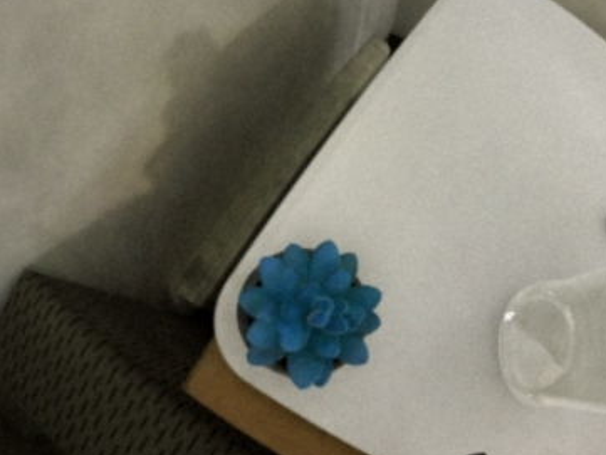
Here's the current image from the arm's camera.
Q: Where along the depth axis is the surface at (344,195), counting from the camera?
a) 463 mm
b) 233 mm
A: b) 233 mm
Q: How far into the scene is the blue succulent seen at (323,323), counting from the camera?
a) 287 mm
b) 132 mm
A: b) 132 mm
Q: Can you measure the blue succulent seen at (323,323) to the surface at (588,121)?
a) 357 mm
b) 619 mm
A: a) 357 mm
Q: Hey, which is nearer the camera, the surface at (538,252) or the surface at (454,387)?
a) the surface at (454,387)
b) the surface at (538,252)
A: a) the surface at (454,387)
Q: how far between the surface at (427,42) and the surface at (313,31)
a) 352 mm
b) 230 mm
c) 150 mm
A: a) 352 mm
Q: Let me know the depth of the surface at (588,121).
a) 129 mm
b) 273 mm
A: b) 273 mm
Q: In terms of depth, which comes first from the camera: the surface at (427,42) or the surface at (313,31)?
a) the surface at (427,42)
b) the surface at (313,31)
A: a) the surface at (427,42)
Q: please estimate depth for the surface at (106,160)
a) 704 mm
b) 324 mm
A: b) 324 mm
